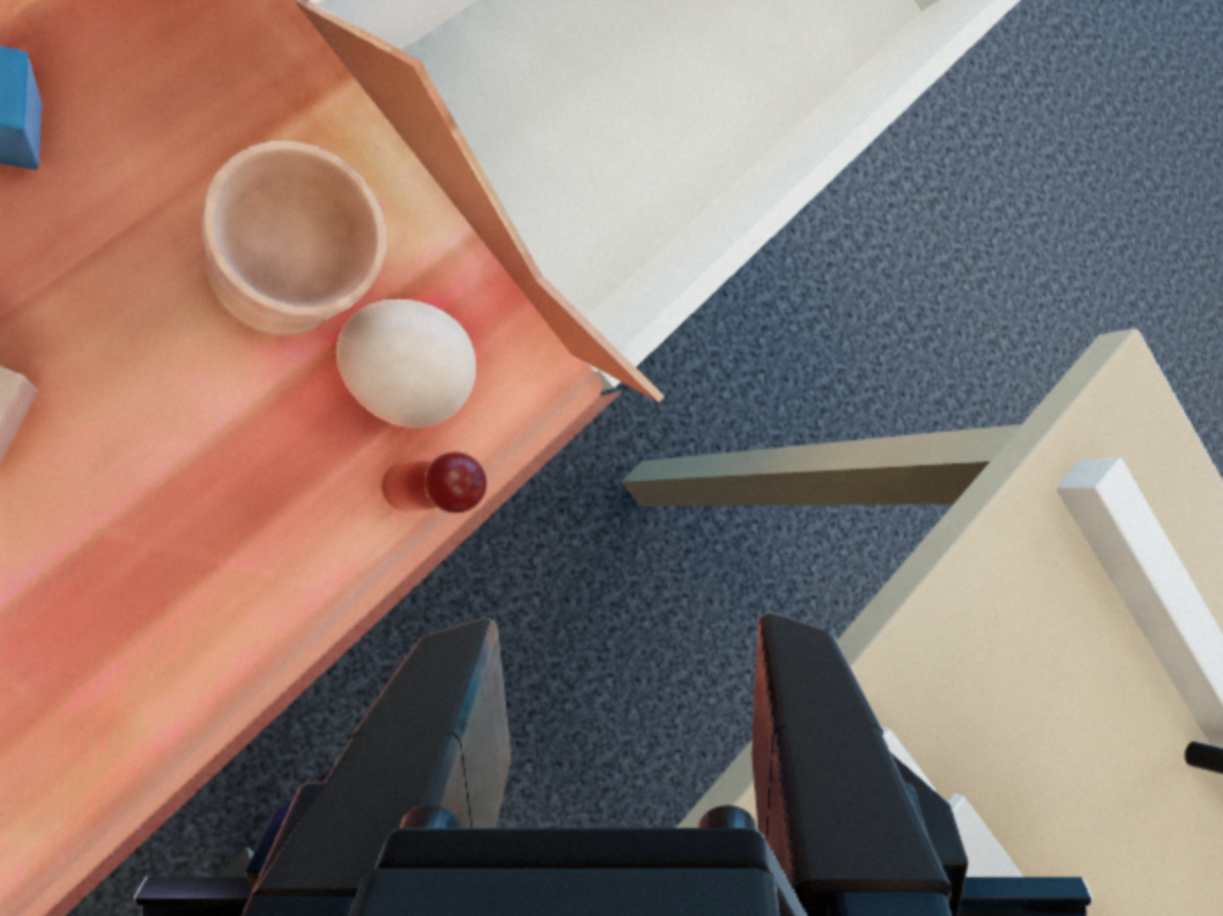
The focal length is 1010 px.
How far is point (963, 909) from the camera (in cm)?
10.6
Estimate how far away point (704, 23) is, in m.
0.525
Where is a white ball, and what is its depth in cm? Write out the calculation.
Location: (407, 363)
Opposite edges: (337, 363), (475, 363)
Apparent size = 475 - 337 = 138 px
Physical size: about 4.1 cm
Depth = focal length * physical size / apparent size = 1010 * 4.1 / 138 = 30.0 cm
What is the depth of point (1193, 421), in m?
1.314
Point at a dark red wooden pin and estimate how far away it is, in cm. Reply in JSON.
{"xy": [422, 488], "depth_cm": 29.6}
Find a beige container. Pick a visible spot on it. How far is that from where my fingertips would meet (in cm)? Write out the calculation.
Where the fingertips would meet: at (622, 703), depth: about 14.1 cm
Beige container: at (286, 279), depth: about 28.6 cm
Forward = object depth - fingertip depth = 28.6 - 14.1 = 14.5 cm
Right of the fingertips: about -10.2 cm
Down from the fingertips: about -9.6 cm
Distance = sqrt(forward^2 + right^2 + down^2) = sqrt(14.5^2 + (-10.2)^2 + (-9.6)^2) = 20.2 cm
